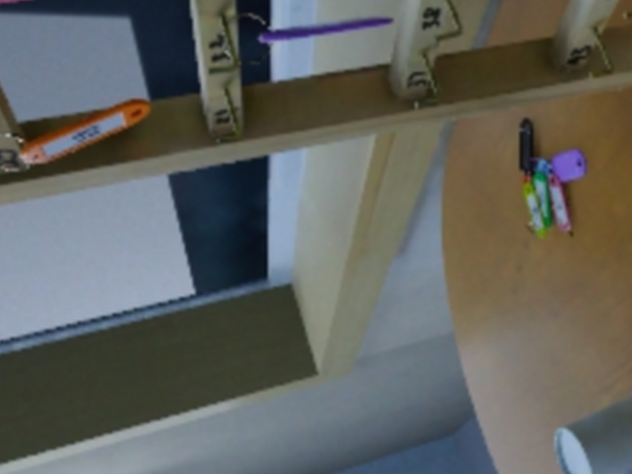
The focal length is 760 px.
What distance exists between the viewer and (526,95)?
367 mm

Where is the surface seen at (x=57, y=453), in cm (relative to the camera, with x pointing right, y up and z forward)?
(-49.7, -42.3, 154.5)

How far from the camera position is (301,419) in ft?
6.619

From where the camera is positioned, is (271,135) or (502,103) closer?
(271,135)

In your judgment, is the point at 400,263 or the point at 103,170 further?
the point at 400,263

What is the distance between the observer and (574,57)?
362mm

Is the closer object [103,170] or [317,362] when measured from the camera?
[103,170]

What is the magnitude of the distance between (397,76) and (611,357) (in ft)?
1.175

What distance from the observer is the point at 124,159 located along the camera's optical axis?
1.084ft

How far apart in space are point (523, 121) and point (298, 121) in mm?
356

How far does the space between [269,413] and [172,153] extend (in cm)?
158.4

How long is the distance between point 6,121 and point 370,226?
0.714 meters

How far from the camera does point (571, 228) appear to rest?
0.607m

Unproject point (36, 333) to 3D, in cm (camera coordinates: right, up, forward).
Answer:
(-54.2, -18.9, 156.2)

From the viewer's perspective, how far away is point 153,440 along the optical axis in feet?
5.716

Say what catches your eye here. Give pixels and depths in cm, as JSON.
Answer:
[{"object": "purple tag", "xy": [378, 20], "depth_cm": 27.2}, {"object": "orange tag", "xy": [87, 127], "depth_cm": 29.3}]

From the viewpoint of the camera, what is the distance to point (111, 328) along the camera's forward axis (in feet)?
5.305

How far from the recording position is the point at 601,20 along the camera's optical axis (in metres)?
0.342
